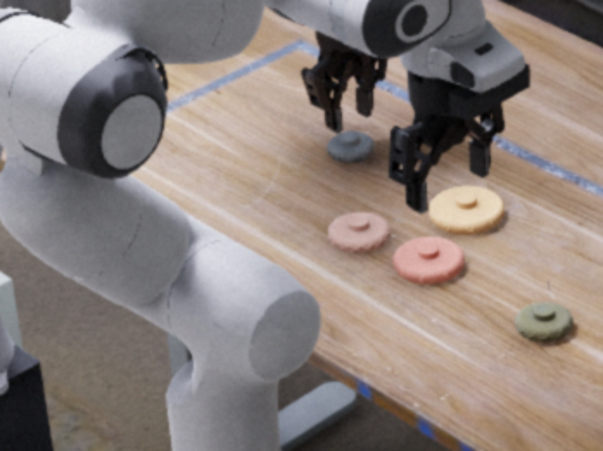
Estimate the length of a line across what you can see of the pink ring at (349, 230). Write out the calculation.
Actual size ≈ 7.6 cm
Edges: (328, 233), (390, 233)
Size in the image = 390 - 328 = 62 px
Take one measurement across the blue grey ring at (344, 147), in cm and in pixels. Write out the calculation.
Actual size ≈ 6.2 cm
Edges: (326, 147), (374, 147)
Size in the image = 374 - 326 = 48 px
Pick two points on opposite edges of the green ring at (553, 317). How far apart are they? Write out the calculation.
Actual size ≈ 6.7 cm
Edges: (514, 322), (573, 322)
Size in the image = 573 - 514 = 59 px
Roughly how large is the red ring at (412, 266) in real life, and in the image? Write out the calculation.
Actual size ≈ 8.7 cm
Edges: (392, 260), (464, 260)
Size in the image = 464 - 392 = 72 px
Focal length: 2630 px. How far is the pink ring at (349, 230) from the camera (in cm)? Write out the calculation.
Distance = focal length · actual size / size in the image = 2630 · 7.6 / 62 = 322.4 cm
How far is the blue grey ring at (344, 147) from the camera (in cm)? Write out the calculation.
Distance = focal length · actual size / size in the image = 2630 · 6.2 / 48 = 339.7 cm
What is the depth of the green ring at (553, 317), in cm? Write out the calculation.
Distance = focal length · actual size / size in the image = 2630 · 6.7 / 59 = 298.7 cm
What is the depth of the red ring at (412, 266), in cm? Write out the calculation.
Distance = focal length · actual size / size in the image = 2630 · 8.7 / 72 = 317.8 cm
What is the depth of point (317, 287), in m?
3.146
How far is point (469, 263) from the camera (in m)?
3.169
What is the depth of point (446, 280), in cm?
313.6
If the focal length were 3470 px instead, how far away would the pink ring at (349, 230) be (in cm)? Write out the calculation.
Distance = focal length · actual size / size in the image = 3470 · 7.6 / 62 = 425.4 cm
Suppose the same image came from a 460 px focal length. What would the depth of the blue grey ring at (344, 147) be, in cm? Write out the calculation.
Distance = focal length · actual size / size in the image = 460 · 6.2 / 48 = 59.4 cm
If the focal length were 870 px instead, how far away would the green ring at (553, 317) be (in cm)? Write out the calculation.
Distance = focal length · actual size / size in the image = 870 · 6.7 / 59 = 98.8 cm
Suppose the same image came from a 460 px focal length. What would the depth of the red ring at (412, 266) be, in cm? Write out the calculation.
Distance = focal length · actual size / size in the image = 460 · 8.7 / 72 = 55.6 cm
